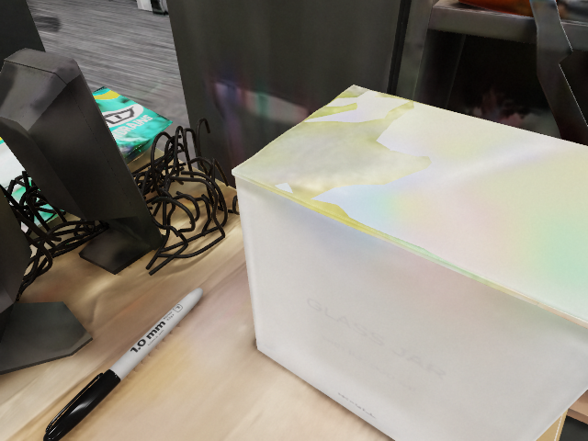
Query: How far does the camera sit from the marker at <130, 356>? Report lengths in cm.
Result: About 27.3 cm.
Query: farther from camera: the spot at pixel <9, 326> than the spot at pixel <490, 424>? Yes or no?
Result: Yes
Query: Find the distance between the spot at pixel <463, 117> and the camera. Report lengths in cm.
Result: Roughly 22.1 cm.
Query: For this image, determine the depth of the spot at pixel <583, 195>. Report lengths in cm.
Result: Its depth is about 16.9 cm.
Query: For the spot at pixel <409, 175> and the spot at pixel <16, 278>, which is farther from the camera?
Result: My answer is the spot at pixel <16, 278>.
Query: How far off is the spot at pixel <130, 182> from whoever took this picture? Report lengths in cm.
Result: Around 31.2 cm.
